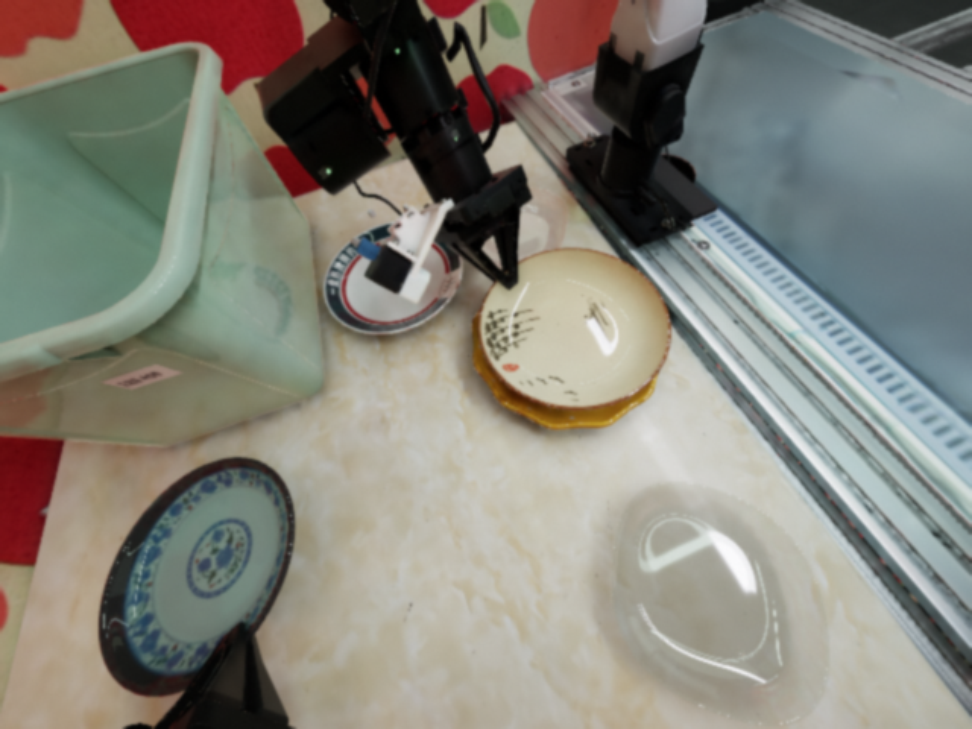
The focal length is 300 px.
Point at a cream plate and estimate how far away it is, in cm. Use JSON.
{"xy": [549, 336], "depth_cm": 30.9}
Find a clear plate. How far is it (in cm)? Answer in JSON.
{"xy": [735, 597], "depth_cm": 23.2}
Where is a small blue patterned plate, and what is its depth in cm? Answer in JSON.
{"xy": [161, 623], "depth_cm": 22.4}
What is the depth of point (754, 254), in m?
0.354
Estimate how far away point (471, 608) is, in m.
0.249
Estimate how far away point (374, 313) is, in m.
0.373
